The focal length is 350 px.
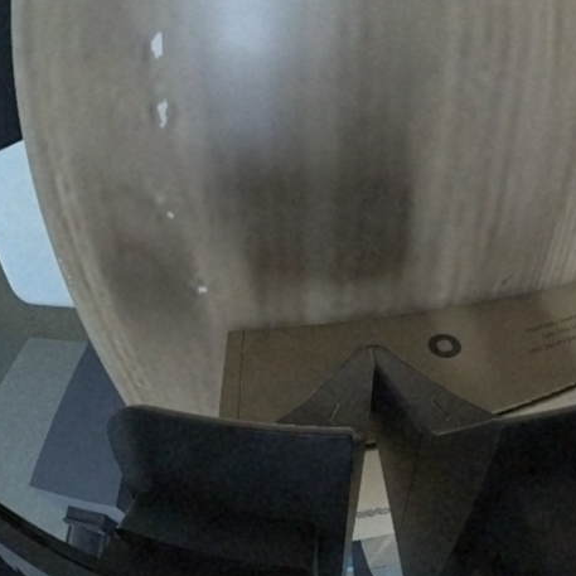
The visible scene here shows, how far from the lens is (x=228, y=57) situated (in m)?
0.09

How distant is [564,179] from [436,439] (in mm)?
138

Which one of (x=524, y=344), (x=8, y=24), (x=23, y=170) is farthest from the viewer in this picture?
(x=23, y=170)

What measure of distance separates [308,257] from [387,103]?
2.49 inches

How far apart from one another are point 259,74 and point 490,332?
135 mm

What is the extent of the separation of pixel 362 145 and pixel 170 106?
0.214 ft

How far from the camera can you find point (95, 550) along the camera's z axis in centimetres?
31.6

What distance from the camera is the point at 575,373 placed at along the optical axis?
106 mm

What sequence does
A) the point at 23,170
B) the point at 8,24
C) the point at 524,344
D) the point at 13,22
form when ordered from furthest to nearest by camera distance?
the point at 23,170
the point at 8,24
the point at 524,344
the point at 13,22

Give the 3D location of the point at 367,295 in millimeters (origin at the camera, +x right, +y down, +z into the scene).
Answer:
(33, 4, 146)

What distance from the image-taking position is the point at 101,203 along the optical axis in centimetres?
11.8

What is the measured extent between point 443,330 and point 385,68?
10.6 cm

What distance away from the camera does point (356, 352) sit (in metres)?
0.10

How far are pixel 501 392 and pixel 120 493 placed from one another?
42.3 centimetres

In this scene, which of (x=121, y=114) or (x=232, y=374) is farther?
(x=232, y=374)

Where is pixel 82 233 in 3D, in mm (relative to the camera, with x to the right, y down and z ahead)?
(-83, -18, 125)

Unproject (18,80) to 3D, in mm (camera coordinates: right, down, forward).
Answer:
(-103, -69, 87)

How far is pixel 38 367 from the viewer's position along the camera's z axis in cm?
122.3

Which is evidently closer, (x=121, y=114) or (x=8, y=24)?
(x=121, y=114)

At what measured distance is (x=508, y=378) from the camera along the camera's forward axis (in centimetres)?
11.3

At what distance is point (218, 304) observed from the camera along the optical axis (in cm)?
14.6

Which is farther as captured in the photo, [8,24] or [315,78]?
[8,24]

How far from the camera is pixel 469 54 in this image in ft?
0.29
